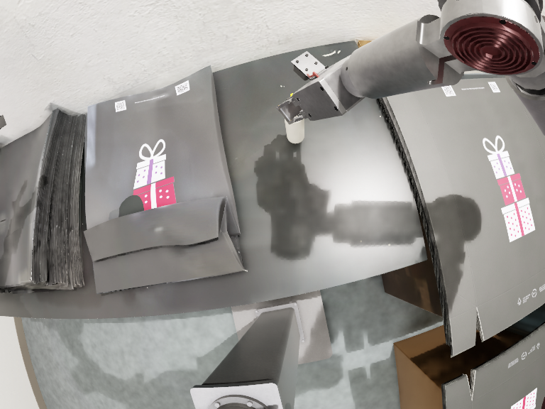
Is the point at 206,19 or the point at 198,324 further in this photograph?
the point at 198,324

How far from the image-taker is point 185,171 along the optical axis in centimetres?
56.3

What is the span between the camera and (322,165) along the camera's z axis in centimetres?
54.4

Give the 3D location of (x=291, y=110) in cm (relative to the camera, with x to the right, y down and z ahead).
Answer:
(2.7, -13.3, 36.3)

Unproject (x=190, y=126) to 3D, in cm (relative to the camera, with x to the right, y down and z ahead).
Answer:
(-19.1, -18.3, 58.8)

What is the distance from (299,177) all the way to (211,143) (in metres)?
0.207

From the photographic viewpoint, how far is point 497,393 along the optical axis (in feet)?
1.224

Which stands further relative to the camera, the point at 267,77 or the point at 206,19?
the point at 267,77

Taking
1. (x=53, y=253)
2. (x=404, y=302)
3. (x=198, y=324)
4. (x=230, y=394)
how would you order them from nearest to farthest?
(x=230, y=394) → (x=53, y=253) → (x=404, y=302) → (x=198, y=324)

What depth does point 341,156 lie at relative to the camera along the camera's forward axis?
543 mm

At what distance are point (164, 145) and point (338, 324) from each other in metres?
1.065

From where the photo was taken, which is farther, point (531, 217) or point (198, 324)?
point (198, 324)

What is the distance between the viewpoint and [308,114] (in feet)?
0.994

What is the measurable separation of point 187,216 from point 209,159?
0.131m

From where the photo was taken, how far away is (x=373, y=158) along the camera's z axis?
53.4 cm

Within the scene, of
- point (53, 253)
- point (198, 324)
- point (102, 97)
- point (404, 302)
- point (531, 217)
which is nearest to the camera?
point (531, 217)

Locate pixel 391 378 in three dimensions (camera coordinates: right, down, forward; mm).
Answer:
(596, 870, 1060)

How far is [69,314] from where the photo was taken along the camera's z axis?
55.0 centimetres

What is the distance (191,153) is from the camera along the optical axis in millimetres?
572

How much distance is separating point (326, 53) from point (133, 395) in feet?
6.267

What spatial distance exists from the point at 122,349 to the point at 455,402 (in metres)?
1.603

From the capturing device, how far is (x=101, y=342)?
126.5cm

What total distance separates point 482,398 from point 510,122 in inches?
27.20
